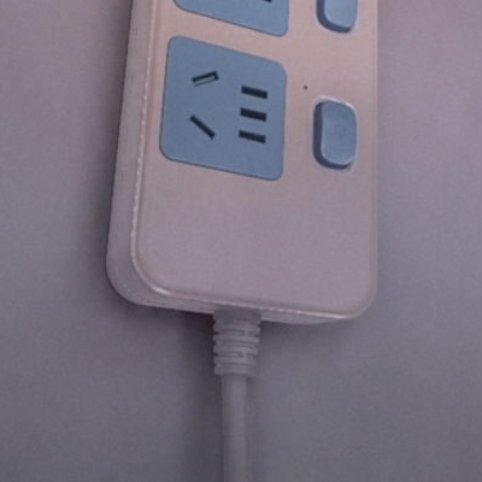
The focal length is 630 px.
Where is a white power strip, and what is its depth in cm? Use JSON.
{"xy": [197, 209], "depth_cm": 15.5}
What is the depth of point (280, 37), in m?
0.174
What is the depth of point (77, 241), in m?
0.173
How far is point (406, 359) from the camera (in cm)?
20.1
